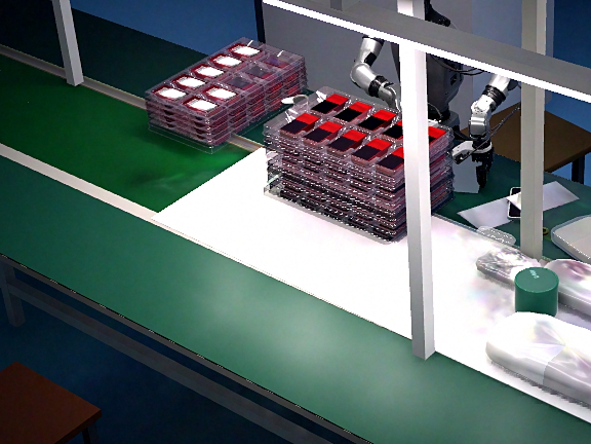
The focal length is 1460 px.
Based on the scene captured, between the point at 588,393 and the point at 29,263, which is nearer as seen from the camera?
the point at 588,393

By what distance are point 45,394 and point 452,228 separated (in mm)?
1223

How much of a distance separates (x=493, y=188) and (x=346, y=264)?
1.809 ft

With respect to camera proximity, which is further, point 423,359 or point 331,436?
point 331,436

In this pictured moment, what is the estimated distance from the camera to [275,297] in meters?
3.85

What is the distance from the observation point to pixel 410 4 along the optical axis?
3.06 meters

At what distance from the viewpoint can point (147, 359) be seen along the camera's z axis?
15.076 ft

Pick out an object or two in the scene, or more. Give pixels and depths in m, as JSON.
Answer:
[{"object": "crinkled clear bag", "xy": [504, 267], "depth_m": 3.820}, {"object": "white bag", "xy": [516, 348], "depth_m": 3.489}, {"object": "grey metal post", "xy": [534, 250], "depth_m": 3.849}]

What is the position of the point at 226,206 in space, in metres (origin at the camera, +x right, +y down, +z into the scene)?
(-0.201, -0.046, 4.234)

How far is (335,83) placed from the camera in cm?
604.8

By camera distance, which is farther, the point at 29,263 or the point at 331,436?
the point at 331,436

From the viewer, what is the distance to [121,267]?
4022 mm

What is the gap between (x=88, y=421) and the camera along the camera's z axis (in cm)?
397.0

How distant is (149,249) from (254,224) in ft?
1.01

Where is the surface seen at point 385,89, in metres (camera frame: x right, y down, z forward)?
(0.266, -0.390, 4.313)

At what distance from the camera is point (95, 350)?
16.219ft

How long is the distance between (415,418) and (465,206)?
91.4cm

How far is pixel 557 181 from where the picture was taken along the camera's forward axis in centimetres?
421.5
